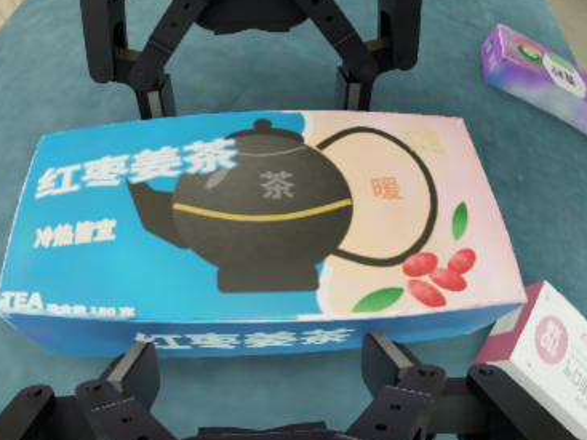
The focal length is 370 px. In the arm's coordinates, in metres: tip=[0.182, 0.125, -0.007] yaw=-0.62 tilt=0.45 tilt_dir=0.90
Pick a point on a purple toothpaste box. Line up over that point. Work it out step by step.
Purple toothpaste box: at (568, 95)
Spot straight below the gripper: (258, 358)
Gap right in the image ≈ 0.298 m
Gap up in the image ≈ 0.198 m
Image right, in the arm's axes = (cos(yaw), sin(yaw)) = (cos(-0.62), sin(-0.62)) = (0.814, -0.581)
Image up, in the arm's axes = (-sin(yaw), cos(yaw)) = (0.581, 0.814)
Move = gap right × image right + gap up × image up = 0.298 × (0.814, -0.581) + 0.198 × (0.581, 0.814) = (0.358, -0.012) m
New position = tip + move = (0.182, 0.125) + (0.358, -0.012) = (0.540, 0.113) m
Length of the move = √(0.358² + (-0.012)²) = 0.358 m
Lined up before the move (within 0.02 m)? 0.358 ≥ 0.02, so no
